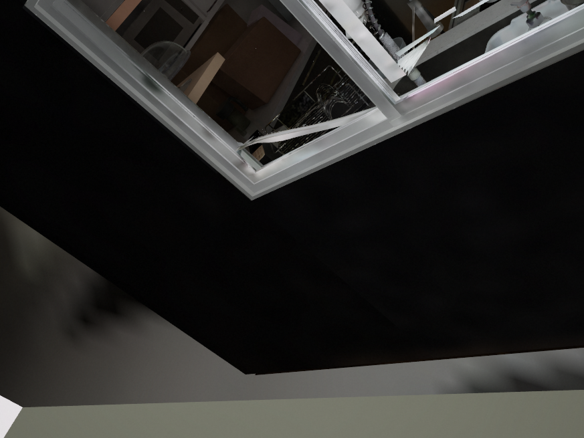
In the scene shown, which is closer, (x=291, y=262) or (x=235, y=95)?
(x=291, y=262)

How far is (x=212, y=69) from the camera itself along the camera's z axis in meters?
2.114

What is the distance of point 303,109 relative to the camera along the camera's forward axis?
2392mm

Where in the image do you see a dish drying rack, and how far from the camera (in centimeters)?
(346, 99), 226.0 centimeters

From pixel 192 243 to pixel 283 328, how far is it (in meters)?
0.652

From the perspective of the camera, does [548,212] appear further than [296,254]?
No

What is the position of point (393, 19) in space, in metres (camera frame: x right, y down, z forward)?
(0.680, -1.346, 3.946)

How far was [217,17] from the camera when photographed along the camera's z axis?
3.500 m

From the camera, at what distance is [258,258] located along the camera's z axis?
7.503ft

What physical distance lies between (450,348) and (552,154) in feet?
3.722

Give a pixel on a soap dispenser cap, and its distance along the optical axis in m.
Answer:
(536, 21), 1.445 m

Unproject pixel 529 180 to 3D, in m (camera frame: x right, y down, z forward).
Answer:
(0.611, -0.099, 1.502)

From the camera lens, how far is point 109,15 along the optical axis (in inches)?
115.47

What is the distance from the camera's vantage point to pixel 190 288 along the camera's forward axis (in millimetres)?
2726

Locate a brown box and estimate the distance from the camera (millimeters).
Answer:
(245, 77), 3170 millimeters

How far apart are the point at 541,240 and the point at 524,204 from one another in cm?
15.7

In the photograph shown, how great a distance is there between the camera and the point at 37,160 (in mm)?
2283

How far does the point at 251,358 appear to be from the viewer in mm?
3162

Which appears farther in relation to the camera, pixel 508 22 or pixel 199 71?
pixel 199 71

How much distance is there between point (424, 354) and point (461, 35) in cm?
127.1
